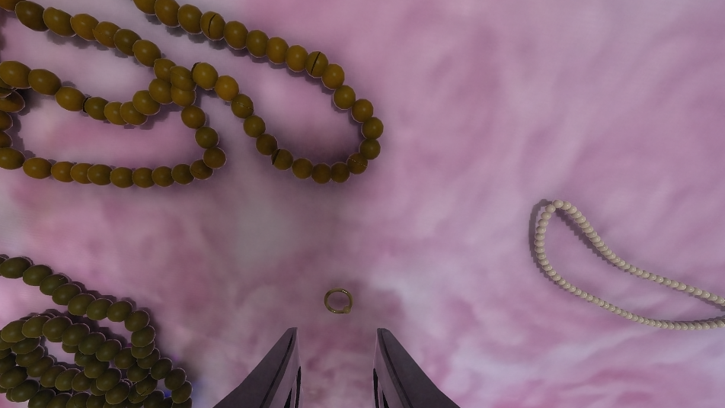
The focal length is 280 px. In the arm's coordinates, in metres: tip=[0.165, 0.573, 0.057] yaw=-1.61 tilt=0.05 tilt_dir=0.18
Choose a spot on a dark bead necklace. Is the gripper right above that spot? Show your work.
Dark bead necklace: pixel (104, 393)
Going straight down, the gripper lands at: (336, 298)
Error right in the picture ≈ -0.103 m
Error up in the picture ≈ -0.043 m
Picture right, in the arm's axes = (cos(yaw), sin(yaw)) = (cos(-1.61), sin(-1.61)) = (-0.039, -0.999)
Picture up, in the arm's axes = (-sin(yaw), cos(yaw)) = (0.999, -0.039)
Move = error right * picture right + error up * picture up = -0.103 * (-0.039, -0.999) + (-0.043) * (0.999, -0.039) = (-0.039, 0.105) m
New position = tip + move = (0.165, 0.573) + (-0.039, 0.105) = (0.126, 0.678) m
Length of the move = sqrt((-0.039)^2 + 0.105^2) = 0.112 m
Lined up (within 0.02 m)? 0.112 >= 0.02, so no
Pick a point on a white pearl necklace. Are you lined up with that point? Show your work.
White pearl necklace: pixel (588, 229)
Going straight down, the gripper lands at: (336, 298)
Error right in the picture ≈ 0.094 m
Error up in the picture ≈ 0.036 m
Picture right, in the arm's axes = (cos(yaw), sin(yaw)) = (cos(-1.61), sin(-1.61)) = (-0.039, -0.999)
Picture up, in the arm's axes = (-sin(yaw), cos(yaw)) = (0.999, -0.039)
Move = error right * picture right + error up * picture up = 0.094 * (-0.039, -0.999) + 0.036 * (0.999, -0.039) = (0.032, -0.095) m
New position = tip + move = (0.165, 0.573) + (0.032, -0.095) = (0.197, 0.478) m
Length of the move = sqrt(0.032^2 + (-0.095)^2) = 0.100 m
Lined up (within 0.02 m)? 0.100 >= 0.02, so no
